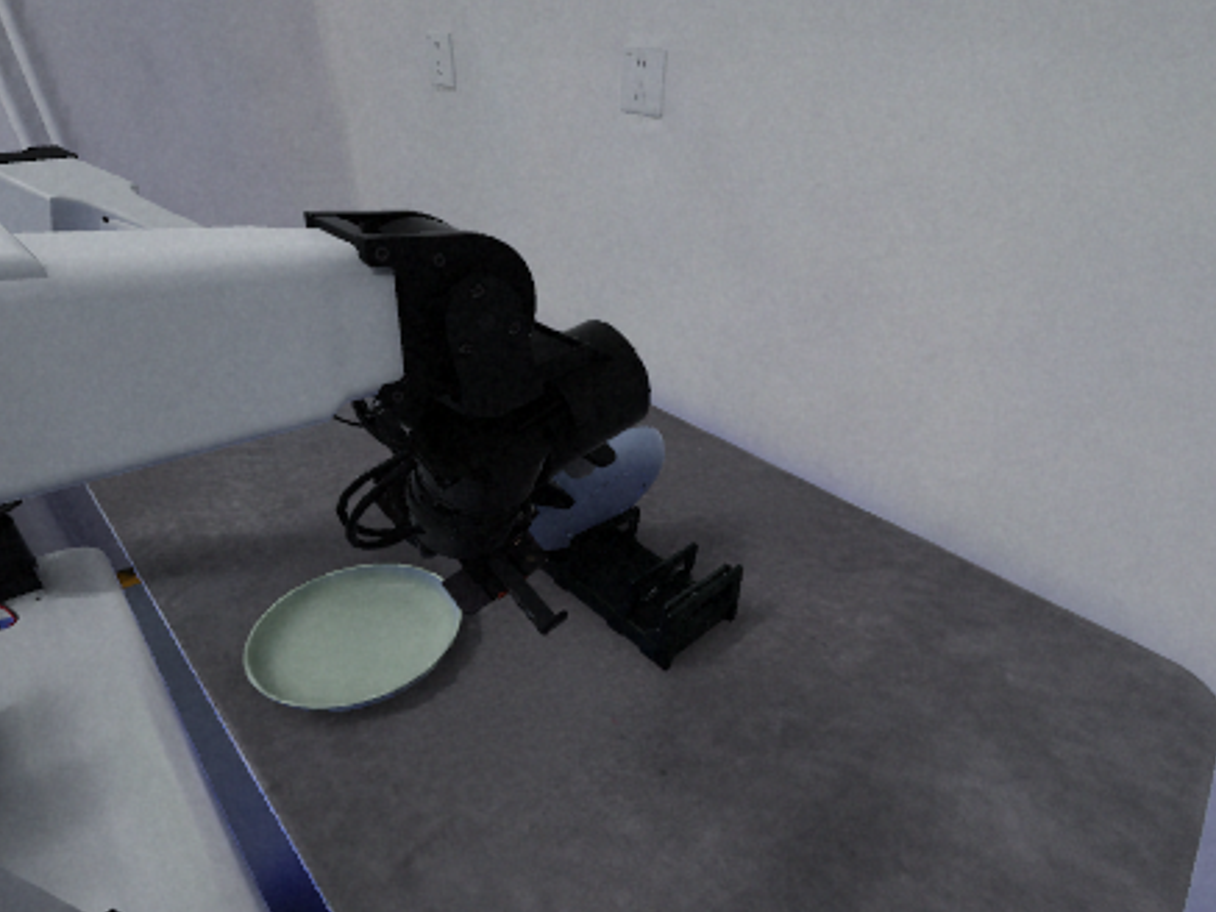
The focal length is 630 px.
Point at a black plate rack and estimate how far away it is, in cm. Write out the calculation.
Pixel: (619, 576)
Endpoints: (591, 528), (714, 628)
Apparent size = √((714 - 591)² + (628 - 528)²) = 159 px
True size ≈ 18.0 cm
Distance from the camera = focal length · true size / apparent size = 630 · 18.0 / 159 = 71.3 cm
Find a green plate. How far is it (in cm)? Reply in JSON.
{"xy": [365, 652], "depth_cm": 63.8}
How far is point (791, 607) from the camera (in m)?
0.75
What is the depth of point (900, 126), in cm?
72.8
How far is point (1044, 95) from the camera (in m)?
0.63
